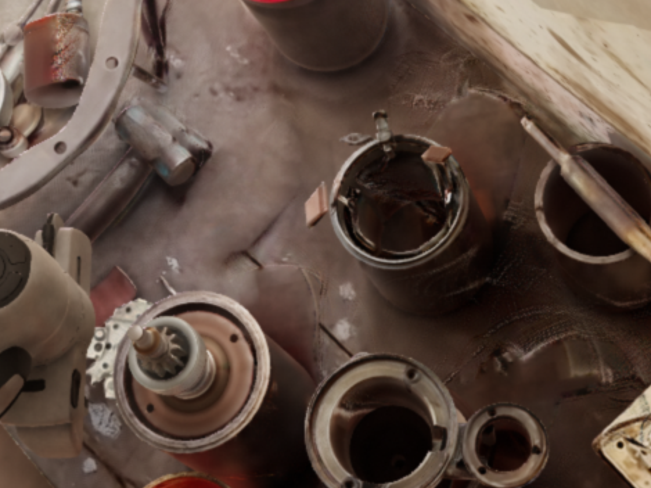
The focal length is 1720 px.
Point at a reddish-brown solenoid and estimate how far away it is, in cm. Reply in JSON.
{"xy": [45, 76], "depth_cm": 160.8}
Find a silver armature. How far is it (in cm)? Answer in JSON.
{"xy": [184, 366], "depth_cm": 134.7}
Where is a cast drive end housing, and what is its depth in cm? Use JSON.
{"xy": [377, 426], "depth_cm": 143.2}
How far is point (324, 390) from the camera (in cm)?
133.5
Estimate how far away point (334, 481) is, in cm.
130.8
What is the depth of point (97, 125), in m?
1.537
